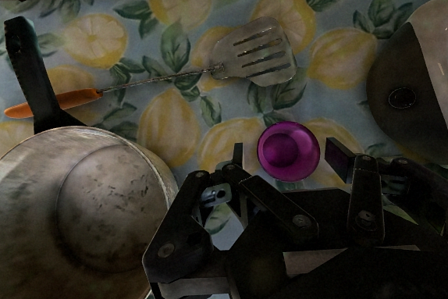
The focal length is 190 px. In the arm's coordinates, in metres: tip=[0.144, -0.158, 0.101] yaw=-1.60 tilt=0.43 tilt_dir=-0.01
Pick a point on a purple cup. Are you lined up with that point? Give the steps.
Purple cup: at (282, 150)
Going straight down, the gripper lands at: (278, 145)
Error right in the picture: about 0.005 m
Error up in the picture: about -0.006 m
Picture right, in the arm's axes = (cos(yaw), sin(yaw)) = (cos(-1.60), sin(-1.60)) = (-0.029, -1.000)
Picture up, in the arm's axes = (-sin(yaw), cos(yaw)) = (1.000, -0.029)
Move = error right * picture right + error up * picture up = 0.005 * (-0.029, -1.000) + (-0.006) * (1.000, -0.029) = (-0.006, -0.005) m
New position = tip + move = (0.144, -0.158) + (-0.006, -0.005) = (0.138, -0.163) m
Length of the move = sqrt((-0.006)^2 + (-0.005)^2) = 0.008 m
Lined up (within 0.02 m)? 0.008 < 0.02, so yes
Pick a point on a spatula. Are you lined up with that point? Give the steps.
Spatula: at (225, 52)
Going straight down, the gripper lands at: (278, 145)
Error right in the picture: about -0.050 m
Error up in the picture: about 0.103 m
Picture right, in the arm's axes = (cos(yaw), sin(yaw)) = (cos(-1.60), sin(-1.60)) = (-0.029, -1.000)
Picture up, in the arm's axes = (-sin(yaw), cos(yaw)) = (1.000, -0.029)
Move = error right * picture right + error up * picture up = -0.050 * (-0.029, -1.000) + 0.103 * (1.000, -0.029) = (0.104, 0.047) m
New position = tip + move = (0.144, -0.158) + (0.104, 0.047) = (0.248, -0.111) m
Length of the move = sqrt(0.104^2 + 0.047^2) = 0.114 m
Lined up (within 0.02 m)? 0.114 >= 0.02, so no
